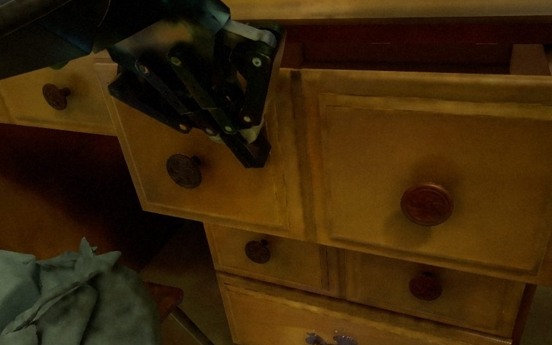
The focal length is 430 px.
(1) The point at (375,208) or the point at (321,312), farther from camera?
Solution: The point at (321,312)
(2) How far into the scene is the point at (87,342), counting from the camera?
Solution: 44.4 centimeters
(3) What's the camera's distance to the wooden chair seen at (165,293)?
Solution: 57.3 centimeters
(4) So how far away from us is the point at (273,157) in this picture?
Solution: 32.5 centimeters
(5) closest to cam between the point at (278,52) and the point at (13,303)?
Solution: The point at (278,52)
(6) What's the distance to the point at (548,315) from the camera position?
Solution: 95.9 centimeters
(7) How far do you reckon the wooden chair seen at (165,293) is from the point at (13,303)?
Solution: 17.2 centimeters
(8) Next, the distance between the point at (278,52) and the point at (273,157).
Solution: 11.2 centimeters
